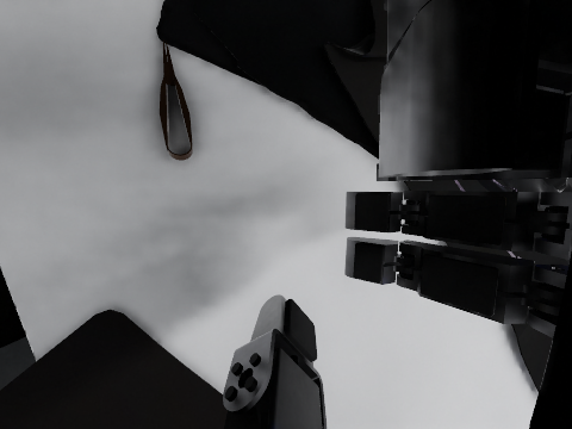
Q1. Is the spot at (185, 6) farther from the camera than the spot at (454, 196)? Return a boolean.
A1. True

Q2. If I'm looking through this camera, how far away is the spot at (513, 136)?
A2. Approximately 30 millimetres.

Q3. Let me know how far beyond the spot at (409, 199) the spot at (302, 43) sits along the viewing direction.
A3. Approximately 93 millimetres.

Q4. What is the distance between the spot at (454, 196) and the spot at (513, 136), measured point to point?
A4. Approximately 92 millimetres.

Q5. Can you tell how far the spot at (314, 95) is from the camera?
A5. Approximately 226 millimetres.

